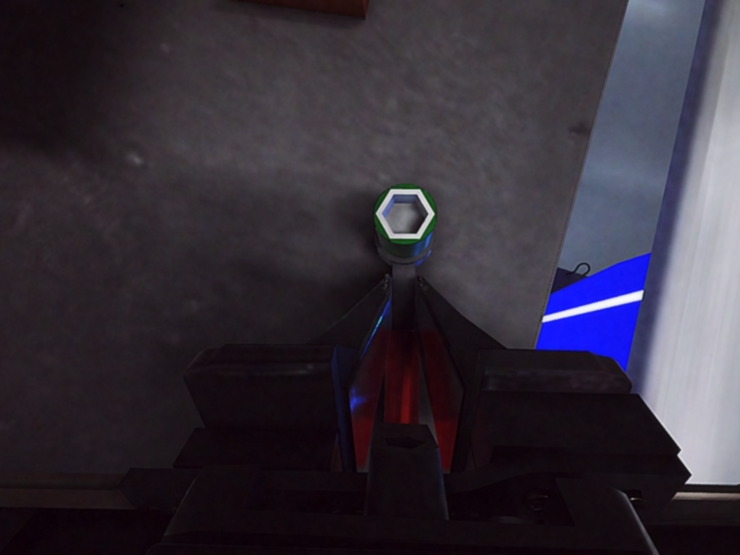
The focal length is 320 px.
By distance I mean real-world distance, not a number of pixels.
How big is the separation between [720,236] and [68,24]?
13.23 inches

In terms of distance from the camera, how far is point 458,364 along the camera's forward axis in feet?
0.237

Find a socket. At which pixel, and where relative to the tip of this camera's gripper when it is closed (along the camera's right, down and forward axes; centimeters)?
[398,221], offset (-0.4, -2.6, -1.8)

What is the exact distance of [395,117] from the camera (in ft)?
0.513

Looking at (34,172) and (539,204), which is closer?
(539,204)

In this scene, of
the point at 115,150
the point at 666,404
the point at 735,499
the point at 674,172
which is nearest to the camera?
the point at 735,499

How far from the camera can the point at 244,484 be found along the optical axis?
0.040m

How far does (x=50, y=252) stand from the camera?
6.55 inches

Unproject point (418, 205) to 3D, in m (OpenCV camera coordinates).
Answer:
(0.019, -0.026, 0.117)

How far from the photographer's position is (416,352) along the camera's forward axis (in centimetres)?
12.9

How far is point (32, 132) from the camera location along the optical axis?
6.95 inches

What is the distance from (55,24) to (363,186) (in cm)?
18.6

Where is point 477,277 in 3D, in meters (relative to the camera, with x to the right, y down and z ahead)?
(0.050, 0.000, 0.142)

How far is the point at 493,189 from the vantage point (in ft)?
0.480

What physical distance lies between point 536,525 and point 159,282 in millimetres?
171

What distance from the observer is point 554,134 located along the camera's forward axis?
0.146 m

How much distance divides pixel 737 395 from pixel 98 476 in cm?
21.3

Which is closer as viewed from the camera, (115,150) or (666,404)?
(666,404)
